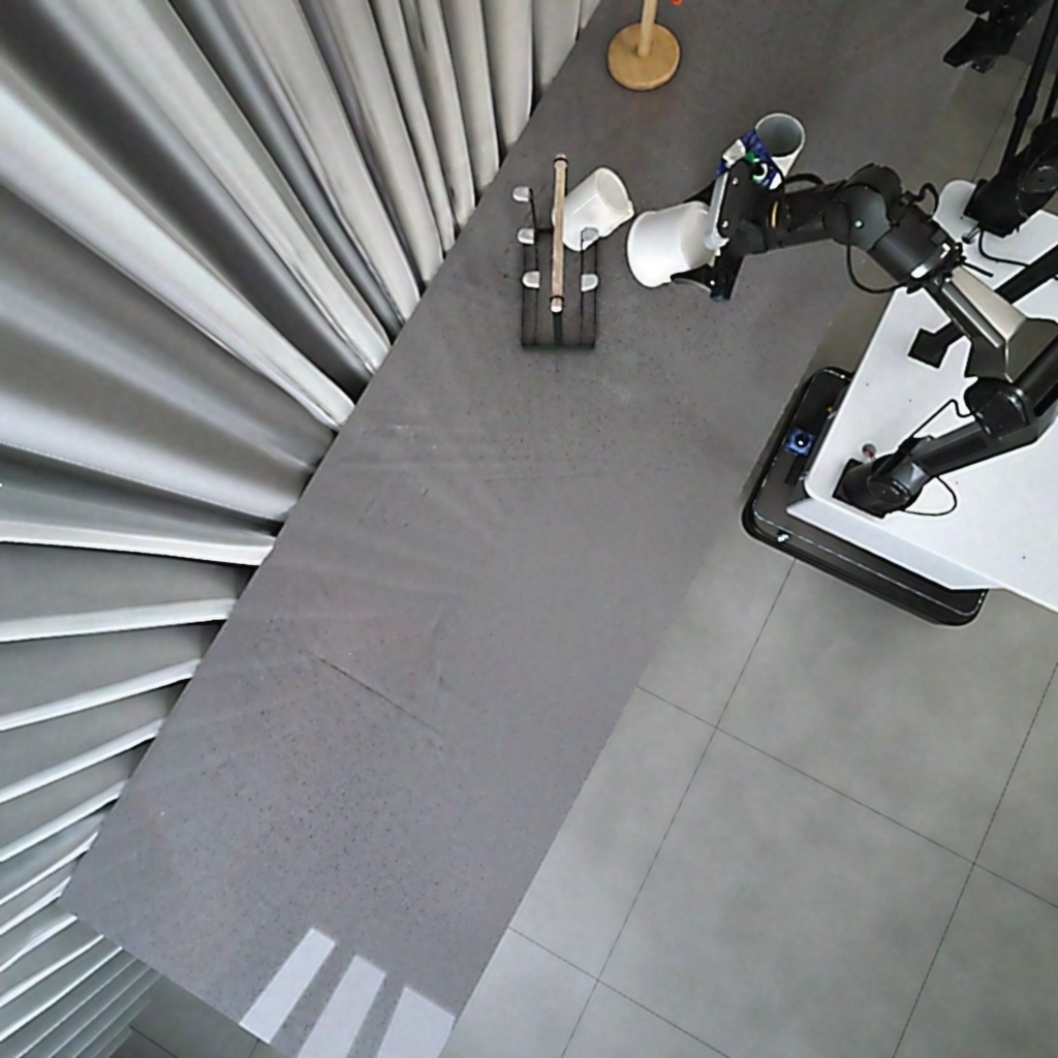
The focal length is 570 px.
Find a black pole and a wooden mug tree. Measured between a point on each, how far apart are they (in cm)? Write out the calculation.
Black pole: at (1043, 61), depth ≈ 120.5 cm
Wooden mug tree: at (658, 55), depth ≈ 104.9 cm
Offset across the image ≈ 86.3 cm
Depth offset = 120.5 - 104.9 = 15.6 cm
Straight-line distance = √(offset across the image² + depth offset²) = √(86.3² + 15.6²) = 87.7 cm
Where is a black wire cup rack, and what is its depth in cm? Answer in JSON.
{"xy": [559, 211], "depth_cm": 84.3}
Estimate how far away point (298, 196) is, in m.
0.755
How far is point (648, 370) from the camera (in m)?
0.988
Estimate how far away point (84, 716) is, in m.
0.850
